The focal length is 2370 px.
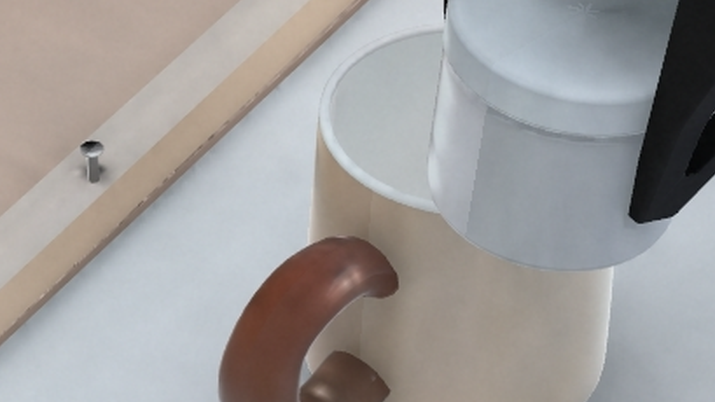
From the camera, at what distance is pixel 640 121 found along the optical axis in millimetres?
516

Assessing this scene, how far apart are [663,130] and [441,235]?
12.2 cm

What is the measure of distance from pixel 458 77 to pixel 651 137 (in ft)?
0.147

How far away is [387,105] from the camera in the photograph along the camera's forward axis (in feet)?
2.260

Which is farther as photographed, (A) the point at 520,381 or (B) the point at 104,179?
(B) the point at 104,179

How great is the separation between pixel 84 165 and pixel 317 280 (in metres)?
0.145

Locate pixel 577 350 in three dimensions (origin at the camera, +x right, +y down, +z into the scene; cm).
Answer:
(6.2, 4.2, 66.6)

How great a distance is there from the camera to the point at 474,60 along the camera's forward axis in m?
0.519

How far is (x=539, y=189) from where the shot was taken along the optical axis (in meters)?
0.528

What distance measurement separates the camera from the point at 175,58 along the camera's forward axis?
2.646ft

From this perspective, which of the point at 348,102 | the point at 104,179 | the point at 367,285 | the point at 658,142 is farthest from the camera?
the point at 104,179

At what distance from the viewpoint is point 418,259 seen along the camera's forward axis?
2.067 ft

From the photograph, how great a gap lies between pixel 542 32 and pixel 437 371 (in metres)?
0.154

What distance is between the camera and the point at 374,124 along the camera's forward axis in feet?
2.267

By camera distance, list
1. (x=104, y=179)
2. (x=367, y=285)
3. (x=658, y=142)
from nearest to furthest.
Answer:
(x=658, y=142)
(x=367, y=285)
(x=104, y=179)

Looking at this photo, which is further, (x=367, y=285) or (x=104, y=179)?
(x=104, y=179)

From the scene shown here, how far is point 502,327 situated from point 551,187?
0.121 metres

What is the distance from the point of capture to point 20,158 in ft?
2.511

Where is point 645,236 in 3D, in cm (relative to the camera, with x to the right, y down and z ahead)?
(6.7, 0.8, 54.7)

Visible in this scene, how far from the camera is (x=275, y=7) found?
0.799 metres

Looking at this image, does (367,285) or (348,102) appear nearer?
(367,285)

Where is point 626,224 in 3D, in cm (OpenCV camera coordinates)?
(6.1, 0.5, 53.9)

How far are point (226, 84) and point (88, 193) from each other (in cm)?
7.0
